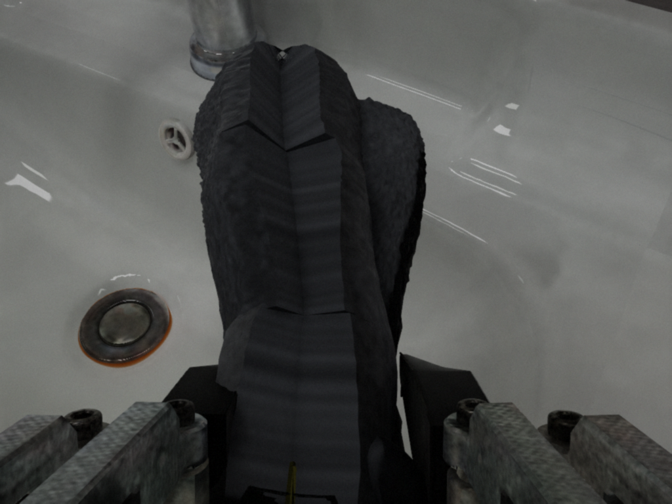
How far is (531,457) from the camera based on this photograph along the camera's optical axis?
6.6 cm

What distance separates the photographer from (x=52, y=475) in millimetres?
61

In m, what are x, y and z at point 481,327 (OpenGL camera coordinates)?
(0.075, -0.039, -0.308)

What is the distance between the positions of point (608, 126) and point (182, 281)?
0.30 metres

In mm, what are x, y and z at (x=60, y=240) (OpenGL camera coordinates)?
(-210, 9, -456)

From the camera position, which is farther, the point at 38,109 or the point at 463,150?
the point at 38,109

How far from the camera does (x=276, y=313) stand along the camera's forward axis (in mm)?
123

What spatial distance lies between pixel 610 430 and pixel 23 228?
0.47m

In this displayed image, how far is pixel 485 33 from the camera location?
333mm

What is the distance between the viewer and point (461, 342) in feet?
1.05

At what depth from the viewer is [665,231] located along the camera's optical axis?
11.63 inches

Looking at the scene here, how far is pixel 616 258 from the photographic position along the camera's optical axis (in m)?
0.30

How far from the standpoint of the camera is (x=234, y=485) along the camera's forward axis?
3.90 inches

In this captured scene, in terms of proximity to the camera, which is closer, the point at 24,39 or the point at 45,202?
the point at 24,39

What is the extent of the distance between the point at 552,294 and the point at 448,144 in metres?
0.11

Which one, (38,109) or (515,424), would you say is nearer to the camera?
(515,424)
